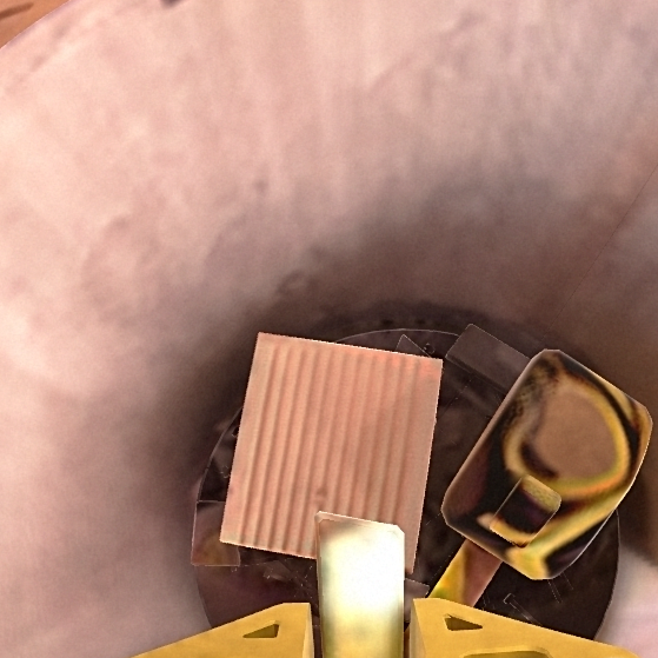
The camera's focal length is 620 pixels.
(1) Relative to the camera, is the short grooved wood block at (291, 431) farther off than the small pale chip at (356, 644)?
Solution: Yes.
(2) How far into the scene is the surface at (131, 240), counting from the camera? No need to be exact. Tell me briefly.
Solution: The surface at (131, 240) is at a depth of 18 cm.
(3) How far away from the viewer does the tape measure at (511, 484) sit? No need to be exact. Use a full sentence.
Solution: In camera coordinates, the tape measure at (511, 484) has a depth of 20 cm.
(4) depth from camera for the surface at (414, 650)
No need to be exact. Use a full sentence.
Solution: In this image, the depth of the surface at (414, 650) is roughly 8 cm.
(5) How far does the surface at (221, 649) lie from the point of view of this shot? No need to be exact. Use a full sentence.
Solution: The distance between the lens and the surface at (221, 649) is 7 cm.
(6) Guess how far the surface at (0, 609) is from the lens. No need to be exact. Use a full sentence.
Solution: In this image, the depth of the surface at (0, 609) is roughly 13 cm.
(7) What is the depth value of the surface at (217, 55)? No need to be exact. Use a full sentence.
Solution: The distance between the lens and the surface at (217, 55) is 15 cm.
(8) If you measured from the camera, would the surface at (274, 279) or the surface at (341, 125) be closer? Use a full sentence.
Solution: Measured from the camera, the closer of the surface at (274, 279) and the surface at (341, 125) is the surface at (341, 125).
